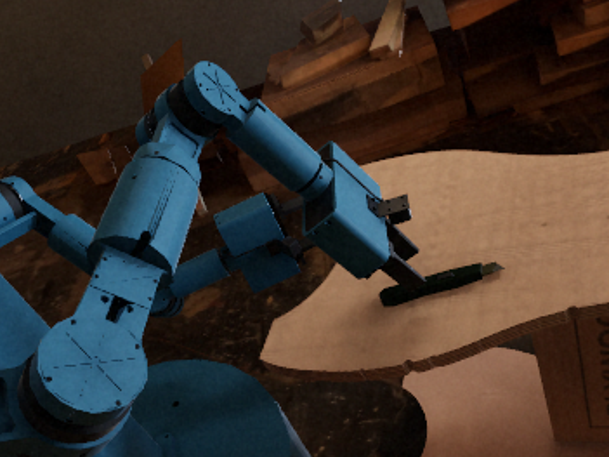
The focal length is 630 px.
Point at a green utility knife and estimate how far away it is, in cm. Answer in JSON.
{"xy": [432, 282], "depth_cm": 76.2}
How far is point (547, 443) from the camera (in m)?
1.116
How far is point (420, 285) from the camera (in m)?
0.766
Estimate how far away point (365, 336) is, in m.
0.763
